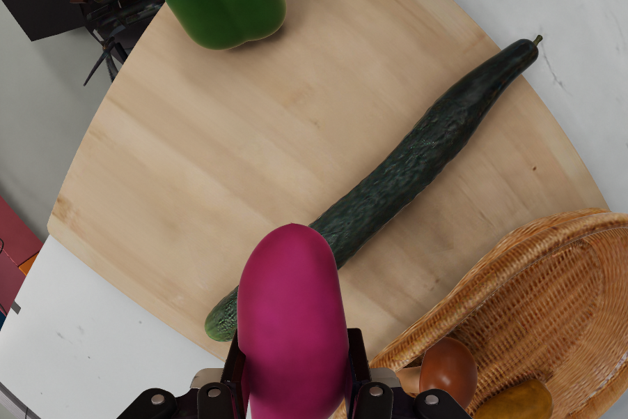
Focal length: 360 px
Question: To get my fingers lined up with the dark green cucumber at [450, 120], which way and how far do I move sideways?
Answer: Right: 10 centimetres

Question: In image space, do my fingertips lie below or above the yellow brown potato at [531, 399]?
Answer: Above

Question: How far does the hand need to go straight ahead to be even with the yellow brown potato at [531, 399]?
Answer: 8 centimetres

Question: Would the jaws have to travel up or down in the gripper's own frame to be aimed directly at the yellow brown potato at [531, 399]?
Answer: Down

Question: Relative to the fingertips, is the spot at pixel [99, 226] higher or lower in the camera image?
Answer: Higher

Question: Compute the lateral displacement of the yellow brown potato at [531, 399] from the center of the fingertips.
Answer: Right: 23 centimetres

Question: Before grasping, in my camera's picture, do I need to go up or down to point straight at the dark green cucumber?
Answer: Up

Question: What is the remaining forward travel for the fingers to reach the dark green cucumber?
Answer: 8 centimetres

